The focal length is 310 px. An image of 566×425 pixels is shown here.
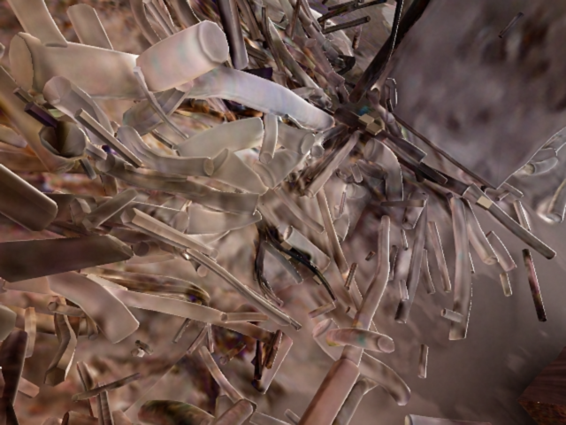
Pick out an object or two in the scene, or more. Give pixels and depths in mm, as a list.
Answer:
- stick (310,251): 164 mm

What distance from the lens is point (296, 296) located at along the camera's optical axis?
0.593 feet

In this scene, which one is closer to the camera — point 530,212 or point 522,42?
point 522,42

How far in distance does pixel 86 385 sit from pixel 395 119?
203 millimetres

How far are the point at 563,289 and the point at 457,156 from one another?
0.355 feet

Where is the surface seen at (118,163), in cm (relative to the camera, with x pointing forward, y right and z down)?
(7.4, -4.0, -1.2)

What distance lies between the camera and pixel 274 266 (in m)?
0.186

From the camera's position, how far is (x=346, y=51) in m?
0.313

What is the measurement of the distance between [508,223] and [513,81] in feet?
0.289

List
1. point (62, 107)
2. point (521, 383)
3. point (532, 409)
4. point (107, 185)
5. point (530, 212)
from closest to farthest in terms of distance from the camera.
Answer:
1. point (62, 107)
2. point (107, 185)
3. point (532, 409)
4. point (521, 383)
5. point (530, 212)

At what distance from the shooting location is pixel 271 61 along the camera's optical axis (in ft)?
0.674

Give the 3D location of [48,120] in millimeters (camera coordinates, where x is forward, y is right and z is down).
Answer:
(62, -48, -19)

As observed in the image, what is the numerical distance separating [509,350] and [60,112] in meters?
0.228

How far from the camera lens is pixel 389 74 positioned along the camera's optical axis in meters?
0.160

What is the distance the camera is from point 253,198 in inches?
4.48

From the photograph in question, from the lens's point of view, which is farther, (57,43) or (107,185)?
(107,185)

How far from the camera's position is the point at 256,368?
0.123 meters

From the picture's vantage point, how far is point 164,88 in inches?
3.08
